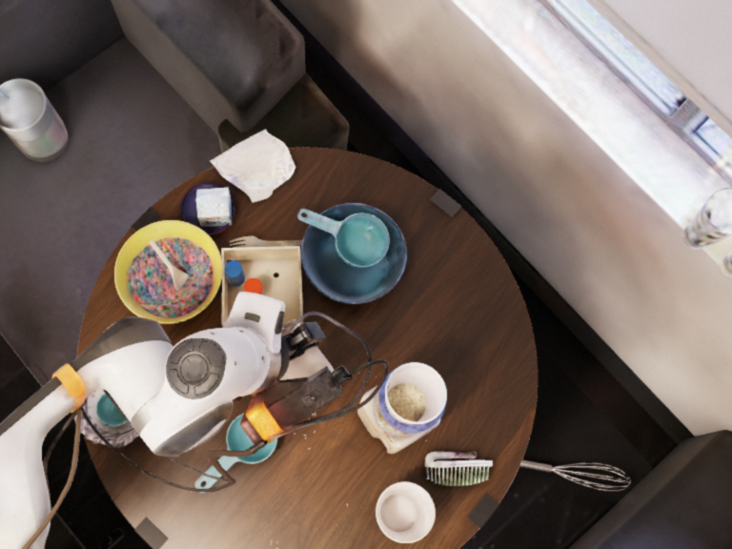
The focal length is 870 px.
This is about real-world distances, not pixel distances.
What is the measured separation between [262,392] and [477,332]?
1.571 ft

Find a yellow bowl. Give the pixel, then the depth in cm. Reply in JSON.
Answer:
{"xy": [160, 233], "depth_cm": 145.2}

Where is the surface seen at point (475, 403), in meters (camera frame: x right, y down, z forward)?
(0.180, 0.213, 1.451)

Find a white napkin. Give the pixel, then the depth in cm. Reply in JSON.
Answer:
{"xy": [268, 152], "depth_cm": 154.3}

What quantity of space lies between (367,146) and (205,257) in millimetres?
1344

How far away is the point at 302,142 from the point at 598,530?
4.093 feet

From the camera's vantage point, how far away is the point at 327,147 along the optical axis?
82.98 inches

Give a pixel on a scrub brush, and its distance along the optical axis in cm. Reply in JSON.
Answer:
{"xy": [437, 456], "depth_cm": 140.7}

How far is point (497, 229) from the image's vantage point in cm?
254.1

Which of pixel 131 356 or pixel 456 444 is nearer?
pixel 131 356

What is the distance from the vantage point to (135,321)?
105.2cm

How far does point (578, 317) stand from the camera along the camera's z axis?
8.160 ft

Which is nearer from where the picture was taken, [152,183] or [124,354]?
[124,354]

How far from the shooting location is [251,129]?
2.107 meters

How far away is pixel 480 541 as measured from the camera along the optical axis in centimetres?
242.7

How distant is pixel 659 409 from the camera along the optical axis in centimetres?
246.5

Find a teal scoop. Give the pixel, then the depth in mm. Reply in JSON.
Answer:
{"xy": [358, 247], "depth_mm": 1503}

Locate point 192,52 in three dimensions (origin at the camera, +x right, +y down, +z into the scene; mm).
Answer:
(-402, -512, 1996)

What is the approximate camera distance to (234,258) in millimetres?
1480

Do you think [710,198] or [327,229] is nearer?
[327,229]

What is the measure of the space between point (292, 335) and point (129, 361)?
27.7cm
